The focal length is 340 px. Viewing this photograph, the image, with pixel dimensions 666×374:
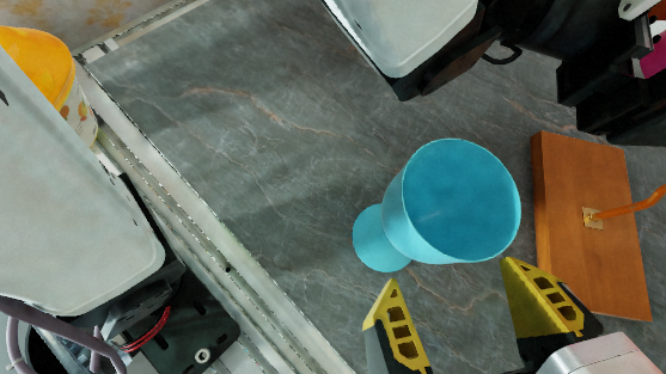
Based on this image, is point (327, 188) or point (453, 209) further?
point (327, 188)

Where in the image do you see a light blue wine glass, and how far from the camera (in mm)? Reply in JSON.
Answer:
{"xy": [453, 221], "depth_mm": 287}

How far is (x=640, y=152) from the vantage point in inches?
18.41

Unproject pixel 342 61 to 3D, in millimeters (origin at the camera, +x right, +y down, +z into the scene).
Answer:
(13, -165, 434)

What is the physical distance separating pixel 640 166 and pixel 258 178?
0.515 meters

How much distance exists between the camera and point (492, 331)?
14.19 inches

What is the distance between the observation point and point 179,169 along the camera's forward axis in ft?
1.180

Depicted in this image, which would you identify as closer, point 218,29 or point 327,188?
point 327,188

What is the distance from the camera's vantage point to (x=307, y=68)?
0.423 metres

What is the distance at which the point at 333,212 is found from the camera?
37.2 cm

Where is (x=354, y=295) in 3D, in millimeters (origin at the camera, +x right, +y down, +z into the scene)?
(22, 112, 349)

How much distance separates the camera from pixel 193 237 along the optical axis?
360mm

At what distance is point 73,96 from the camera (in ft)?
0.976

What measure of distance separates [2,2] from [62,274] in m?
0.389

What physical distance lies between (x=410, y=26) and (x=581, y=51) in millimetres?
165

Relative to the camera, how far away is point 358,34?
14.1 centimetres

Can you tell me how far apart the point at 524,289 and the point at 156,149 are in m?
0.385

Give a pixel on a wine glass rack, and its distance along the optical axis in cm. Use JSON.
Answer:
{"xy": [608, 255], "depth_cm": 38.5}
